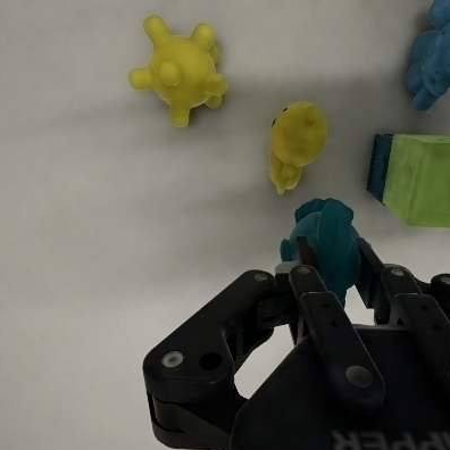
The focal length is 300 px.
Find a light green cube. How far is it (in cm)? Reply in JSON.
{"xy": [438, 176], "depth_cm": 18.6}
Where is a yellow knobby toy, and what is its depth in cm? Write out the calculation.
Location: (190, 71)
Endpoints: (149, 62), (227, 85)
Size in pixels = √((227 − 149)² + (85 − 62)²) = 81 px
True size ≈ 5.8 cm
Depth = focal length × true size / size in pixels = 300 × 5.8 / 81 = 21.5 cm
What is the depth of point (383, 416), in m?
0.068
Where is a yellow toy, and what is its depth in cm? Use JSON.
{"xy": [288, 136], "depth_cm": 20.8}
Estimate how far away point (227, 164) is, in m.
0.290
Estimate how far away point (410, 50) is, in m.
0.250
